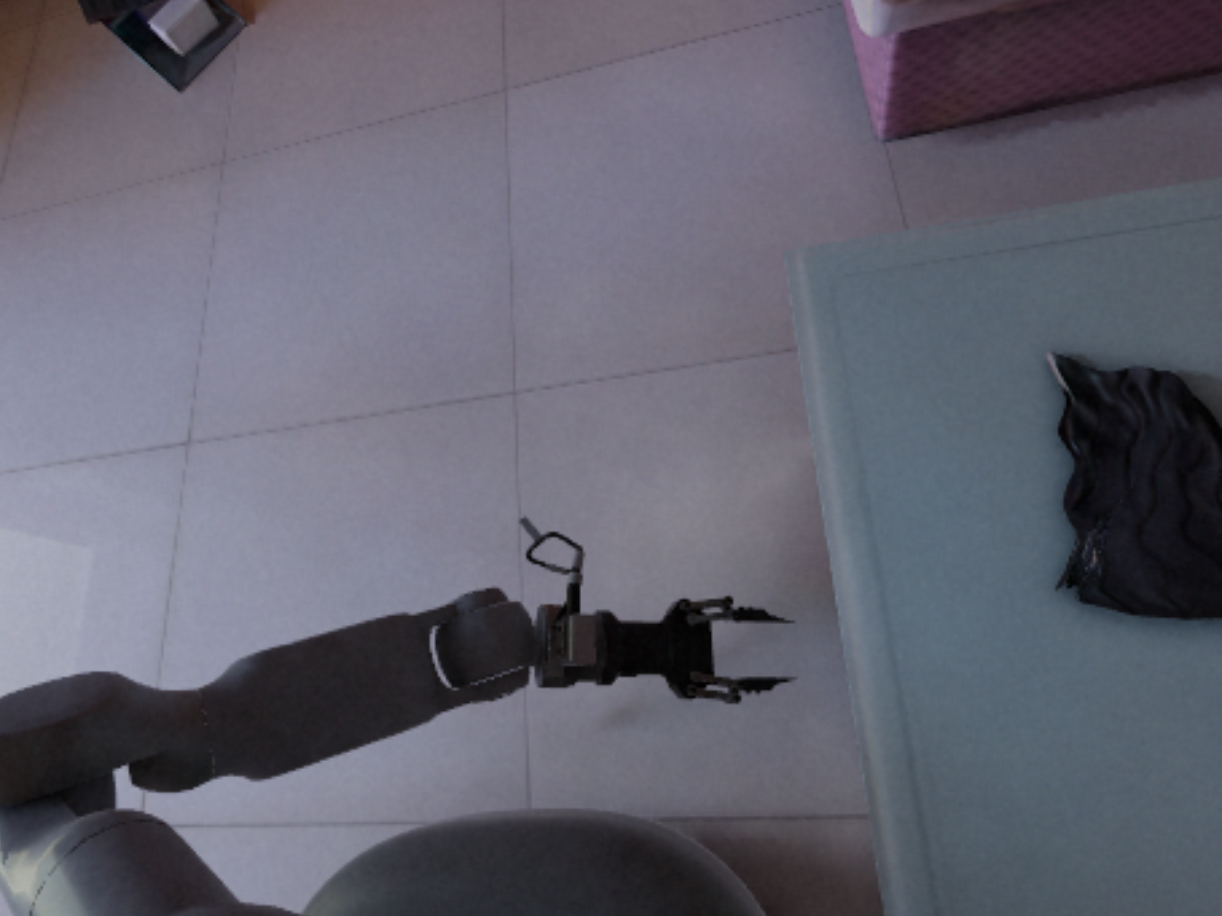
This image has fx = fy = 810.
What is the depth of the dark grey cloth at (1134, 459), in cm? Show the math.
Real size ≈ 18.4 cm
Edges: (1134, 365), (1134, 615)
Size in the image = 615 - 365 = 250 px
Depth = focal length * real size / size in the image = 810 * 18.4 / 250 = 59.6 cm
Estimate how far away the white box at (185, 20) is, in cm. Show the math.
Real size ≈ 12.8 cm
Edges: (164, 42), (206, 0)
Size in the image = sqrt((206 - 164)^2 + (42 - 0)^2) = 59 px
Depth = focal length * real size / size in the image = 810 * 12.8 / 59 = 175.7 cm
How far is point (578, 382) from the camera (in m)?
1.241
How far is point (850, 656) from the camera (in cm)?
60.6
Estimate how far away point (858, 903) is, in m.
0.916
